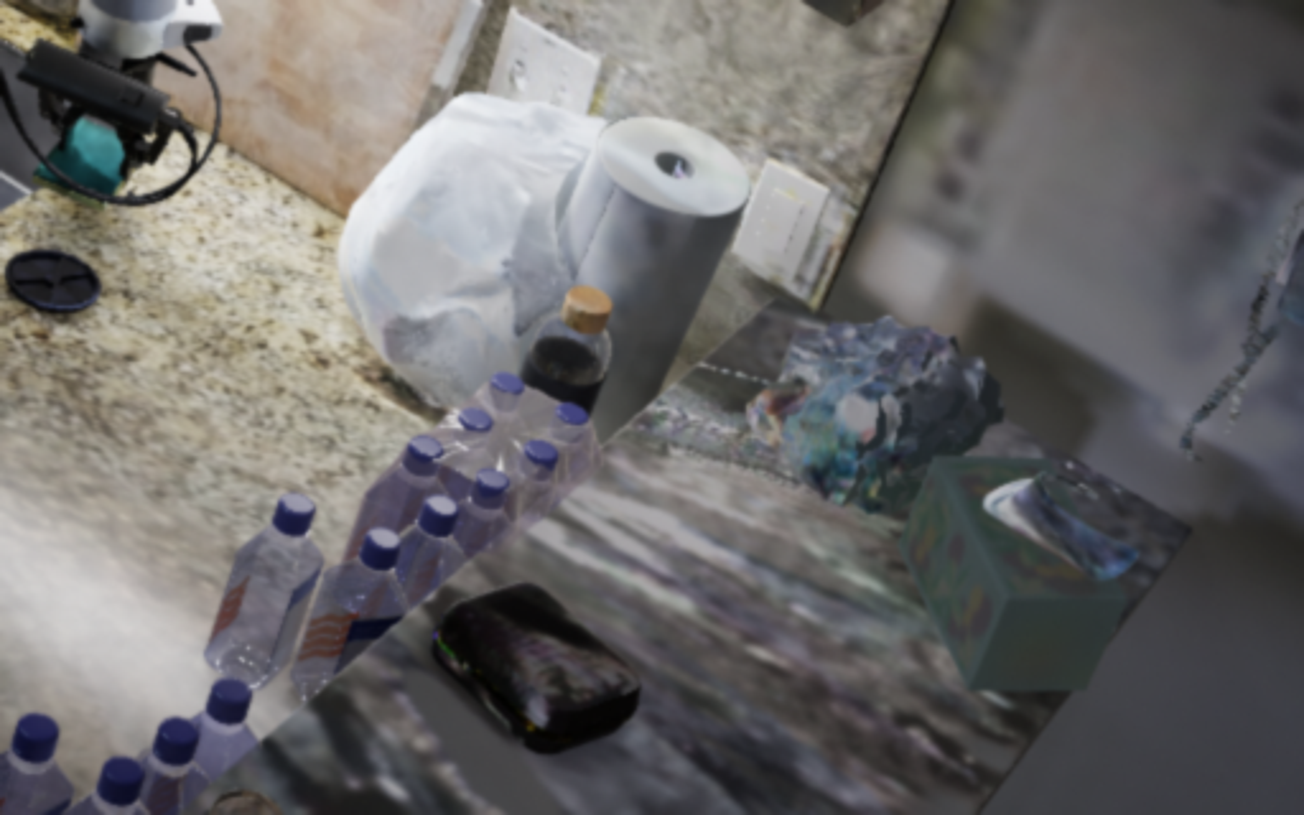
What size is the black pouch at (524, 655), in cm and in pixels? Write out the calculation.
Physical size: about 15.7 cm
Endpoints: (463, 598), (608, 735)
Size in the image = sqrt((608 - 463)^2 + (735 - 598)^2) = 199 px
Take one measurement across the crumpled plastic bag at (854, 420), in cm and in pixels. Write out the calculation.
Physical size: about 18.1 cm
Endpoints: (799, 476), (942, 333)
Size in the image = sqrt((942 - 799)^2 + (476 - 333)^2) = 202 px
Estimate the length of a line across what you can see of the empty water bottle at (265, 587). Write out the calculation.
Physical size: about 7.3 cm
Endpoints: (229, 575), (310, 602)
Size in the image = sqrt((310 - 229)^2 + (602 - 575)^2) = 85 px
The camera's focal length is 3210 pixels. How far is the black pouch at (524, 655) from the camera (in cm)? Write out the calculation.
Distance from the camera = focal length * physical size / size in the image = 3210 * 15.7 / 199 = 253.3 cm
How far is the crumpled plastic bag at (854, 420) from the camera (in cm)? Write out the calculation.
Distance from the camera = focal length * physical size / size in the image = 3210 * 18.1 / 202 = 287.6 cm
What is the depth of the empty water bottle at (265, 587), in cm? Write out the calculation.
Distance from the camera = focal length * physical size / size in the image = 3210 * 7.3 / 85 = 275.7 cm
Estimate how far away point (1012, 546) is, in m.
2.75
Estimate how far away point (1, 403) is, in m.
2.85
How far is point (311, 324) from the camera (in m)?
3.08
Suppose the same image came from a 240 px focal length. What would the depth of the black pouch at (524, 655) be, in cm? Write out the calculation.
Distance from the camera = focal length * physical size / size in the image = 240 * 15.7 / 199 = 18.9 cm
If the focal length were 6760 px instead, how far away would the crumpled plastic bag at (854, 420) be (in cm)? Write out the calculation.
Distance from the camera = focal length * physical size / size in the image = 6760 * 18.1 / 202 = 605.7 cm
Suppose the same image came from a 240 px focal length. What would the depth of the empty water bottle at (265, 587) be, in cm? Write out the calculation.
Distance from the camera = focal length * physical size / size in the image = 240 * 7.3 / 85 = 20.6 cm
